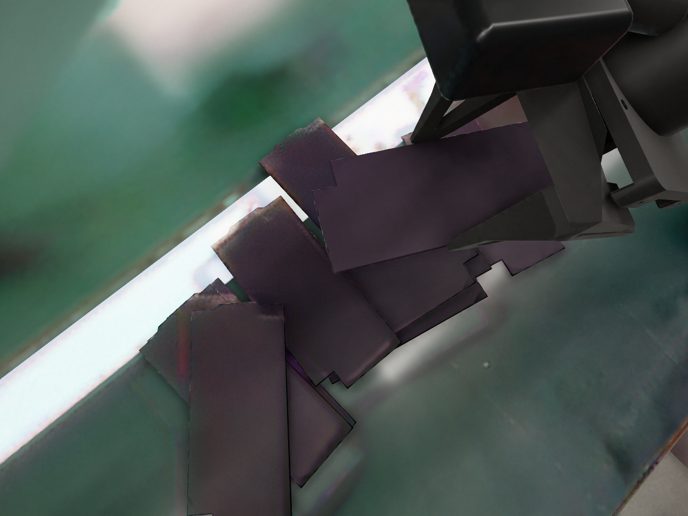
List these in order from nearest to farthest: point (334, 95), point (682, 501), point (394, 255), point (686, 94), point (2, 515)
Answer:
point (686, 94) < point (394, 255) < point (2, 515) < point (334, 95) < point (682, 501)

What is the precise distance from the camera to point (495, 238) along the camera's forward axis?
0.18 m

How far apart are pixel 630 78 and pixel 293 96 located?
270 millimetres

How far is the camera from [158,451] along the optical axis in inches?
10.42

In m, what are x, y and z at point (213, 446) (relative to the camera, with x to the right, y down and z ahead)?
(-0.083, 0.119, 0.259)

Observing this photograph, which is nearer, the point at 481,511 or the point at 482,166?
the point at 482,166

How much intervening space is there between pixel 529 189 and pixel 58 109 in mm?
372

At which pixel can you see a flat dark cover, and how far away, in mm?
(284,255), 296 mm

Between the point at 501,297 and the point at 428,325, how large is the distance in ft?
0.20

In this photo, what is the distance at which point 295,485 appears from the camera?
0.856 ft

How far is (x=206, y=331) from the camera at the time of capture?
0.912ft

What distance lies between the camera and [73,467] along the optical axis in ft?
0.86

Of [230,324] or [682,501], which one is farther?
[682,501]

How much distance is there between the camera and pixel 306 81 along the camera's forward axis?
358 mm

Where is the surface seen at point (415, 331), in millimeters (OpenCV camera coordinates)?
(50, 51, 286)

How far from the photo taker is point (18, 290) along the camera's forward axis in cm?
29.9

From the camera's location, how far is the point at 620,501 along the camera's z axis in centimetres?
26.3

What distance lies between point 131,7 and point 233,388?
1.171ft
